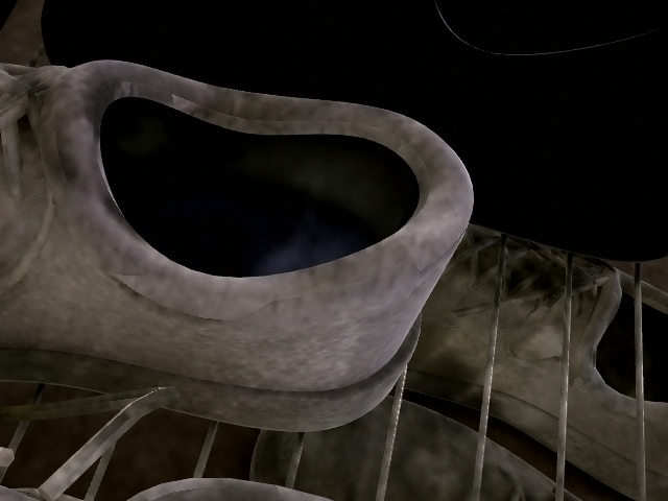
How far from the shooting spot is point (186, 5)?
27.9cm

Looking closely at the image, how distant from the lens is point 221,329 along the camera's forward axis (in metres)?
0.205

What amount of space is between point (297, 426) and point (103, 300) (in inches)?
3.18

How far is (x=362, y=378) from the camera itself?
251 mm

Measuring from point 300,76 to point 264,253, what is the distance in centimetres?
6.4

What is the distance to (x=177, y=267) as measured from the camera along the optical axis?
8.17 inches

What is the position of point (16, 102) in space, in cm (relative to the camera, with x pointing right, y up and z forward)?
(-7.9, 3.7, 19.8)

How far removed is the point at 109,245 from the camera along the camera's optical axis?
201mm

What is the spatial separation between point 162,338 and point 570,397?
0.255m

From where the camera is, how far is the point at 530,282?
39.6 cm

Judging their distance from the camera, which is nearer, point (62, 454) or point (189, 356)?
point (189, 356)

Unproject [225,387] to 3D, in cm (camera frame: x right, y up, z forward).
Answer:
(-3.3, -4.2, 24.3)

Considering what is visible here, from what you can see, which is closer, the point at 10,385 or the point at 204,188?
the point at 204,188

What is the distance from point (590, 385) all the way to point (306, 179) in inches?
7.61

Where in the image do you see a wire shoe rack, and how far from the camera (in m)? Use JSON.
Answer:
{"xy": [488, 365], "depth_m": 0.299}

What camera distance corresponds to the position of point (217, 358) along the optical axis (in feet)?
0.749

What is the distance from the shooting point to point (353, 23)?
0.889 ft

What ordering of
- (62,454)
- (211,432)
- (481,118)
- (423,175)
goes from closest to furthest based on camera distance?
1. (423,175)
2. (211,432)
3. (481,118)
4. (62,454)
